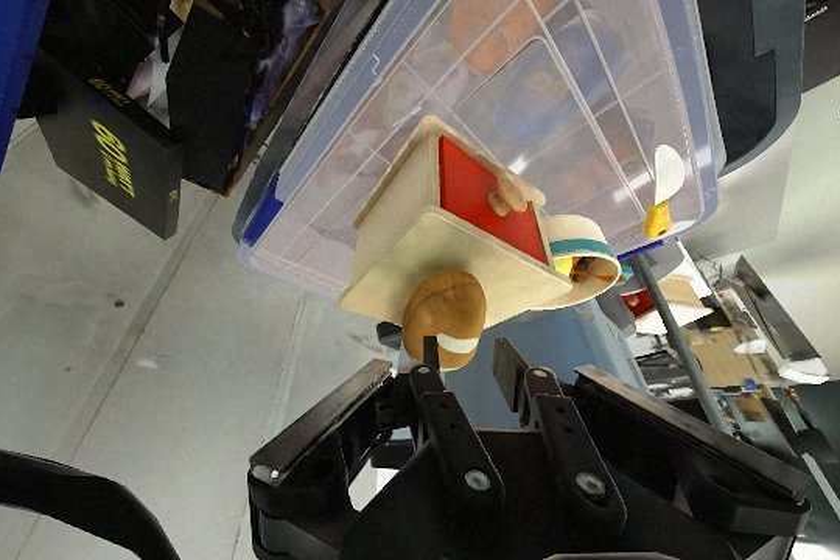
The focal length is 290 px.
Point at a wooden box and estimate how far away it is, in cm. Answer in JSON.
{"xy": [411, 213], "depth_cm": 20.6}
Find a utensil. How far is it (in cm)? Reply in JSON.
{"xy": [658, 226], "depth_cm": 31.5}
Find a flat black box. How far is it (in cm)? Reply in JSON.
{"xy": [91, 145], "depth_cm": 35.7}
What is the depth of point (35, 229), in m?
0.791
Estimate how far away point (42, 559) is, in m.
0.613
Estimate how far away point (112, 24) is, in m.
0.260
